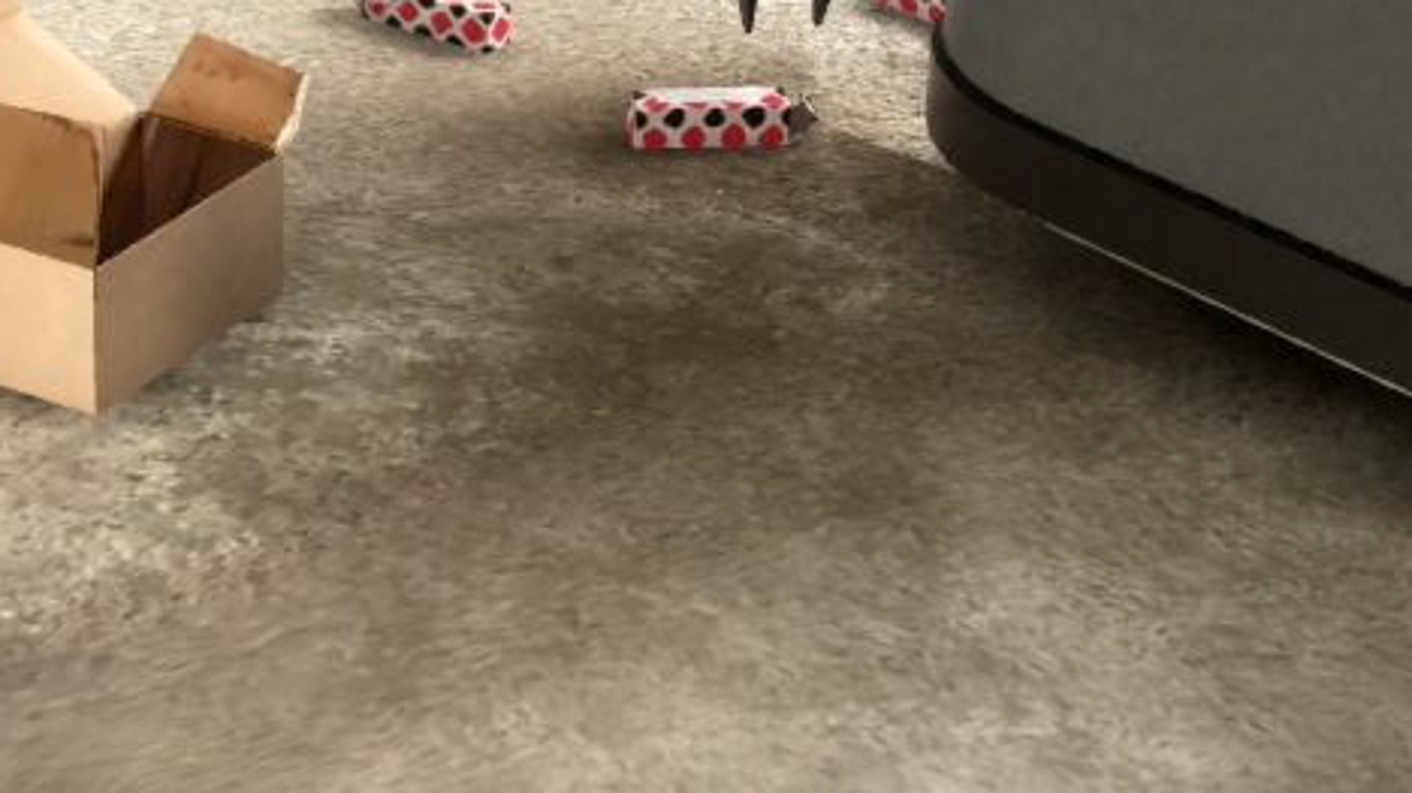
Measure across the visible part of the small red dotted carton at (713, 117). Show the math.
True size ≈ 10.1 cm
Edges: (627, 117), (817, 117)
Apparent size = 817 - 627 = 190 px
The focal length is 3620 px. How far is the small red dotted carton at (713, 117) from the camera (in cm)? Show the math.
Depth = focal length * true size / apparent size = 3620 * 10.1 / 190 = 192.4 cm
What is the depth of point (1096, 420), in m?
1.640
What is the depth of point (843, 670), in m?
1.429
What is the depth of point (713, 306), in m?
1.728
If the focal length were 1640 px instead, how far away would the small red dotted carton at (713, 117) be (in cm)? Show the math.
Depth = focal length * true size / apparent size = 1640 * 10.1 / 190 = 87.2 cm
